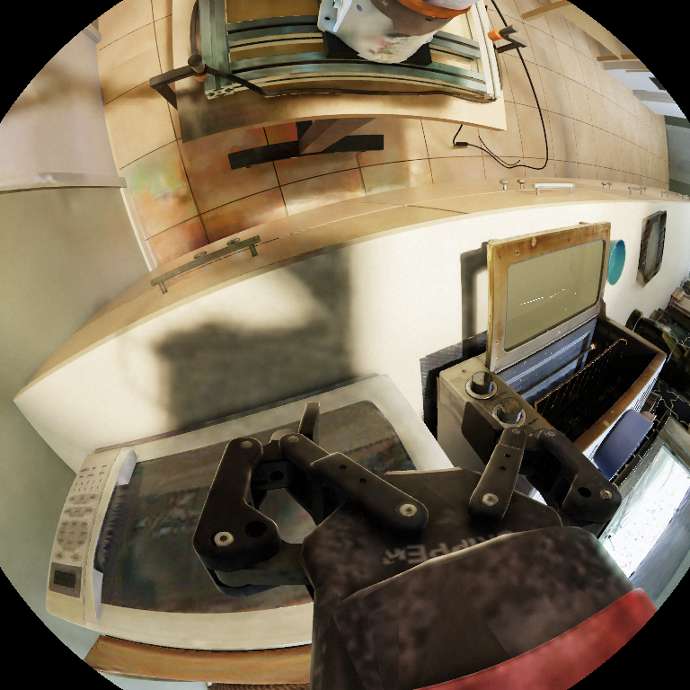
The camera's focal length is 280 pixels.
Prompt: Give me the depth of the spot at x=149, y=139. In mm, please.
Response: About 744 millimeters.

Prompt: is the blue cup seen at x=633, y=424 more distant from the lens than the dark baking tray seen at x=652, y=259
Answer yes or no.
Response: No.

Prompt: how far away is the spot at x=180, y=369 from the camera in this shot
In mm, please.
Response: About 322 millimeters.

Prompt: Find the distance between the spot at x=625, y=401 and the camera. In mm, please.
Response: About 254 millimeters.

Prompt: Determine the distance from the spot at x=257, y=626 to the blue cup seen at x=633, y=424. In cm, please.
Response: About 47.3 centimeters.

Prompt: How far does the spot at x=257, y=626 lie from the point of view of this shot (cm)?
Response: About 13.4 centimeters.

